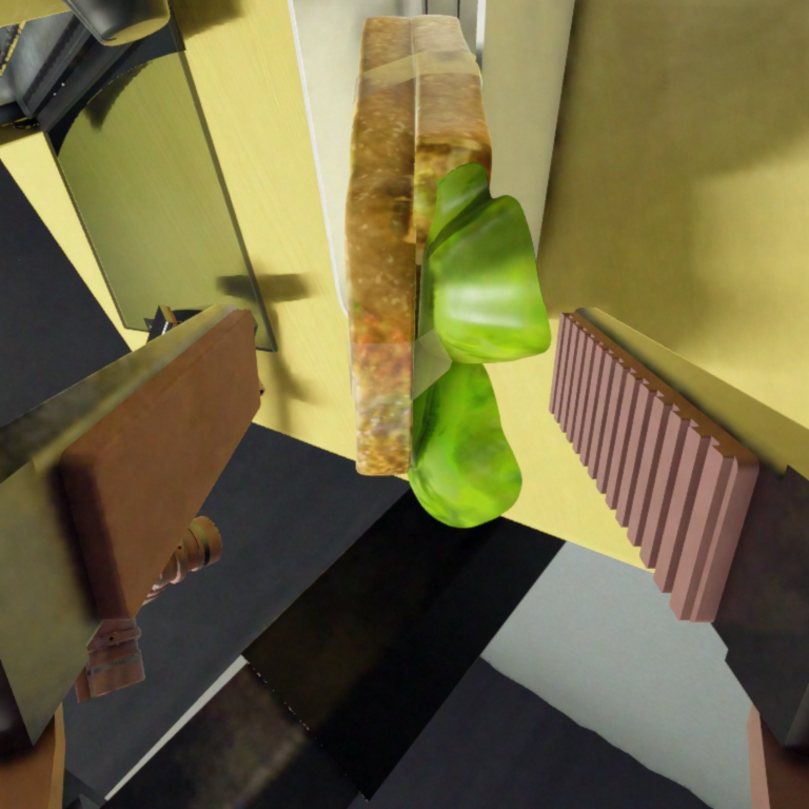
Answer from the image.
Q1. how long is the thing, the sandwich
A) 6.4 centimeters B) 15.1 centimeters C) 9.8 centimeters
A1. B)

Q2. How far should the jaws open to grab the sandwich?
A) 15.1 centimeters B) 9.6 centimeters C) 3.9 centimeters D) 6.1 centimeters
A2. C)

